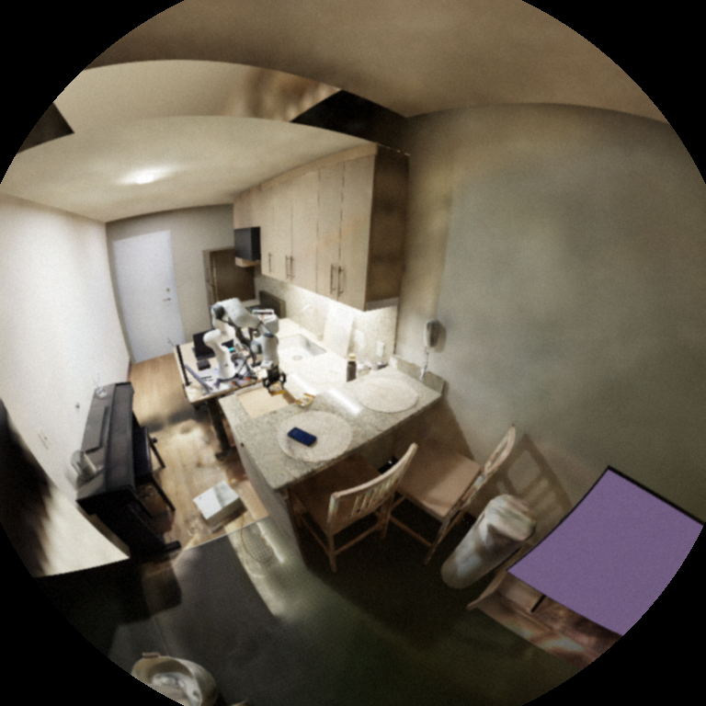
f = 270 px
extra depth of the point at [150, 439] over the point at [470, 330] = 0.39 m
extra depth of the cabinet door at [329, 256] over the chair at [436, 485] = 0.37 m
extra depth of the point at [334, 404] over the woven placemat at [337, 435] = 0.23 m
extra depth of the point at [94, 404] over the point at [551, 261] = 0.55 m
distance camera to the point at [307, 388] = 1.89 m
